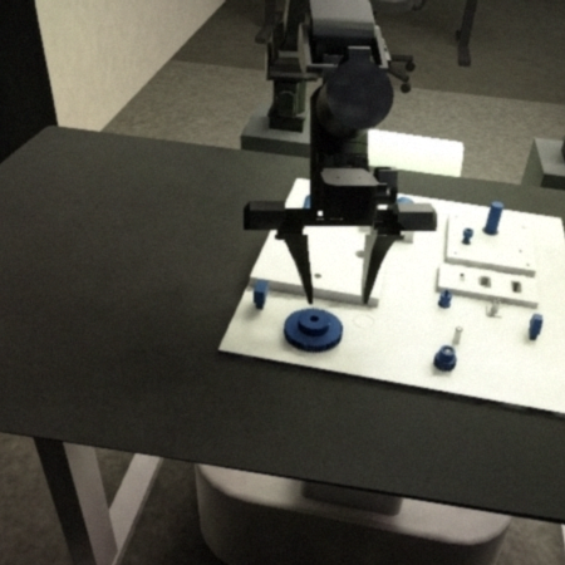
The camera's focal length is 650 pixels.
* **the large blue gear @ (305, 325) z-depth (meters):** 0.67
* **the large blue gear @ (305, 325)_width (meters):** 0.06
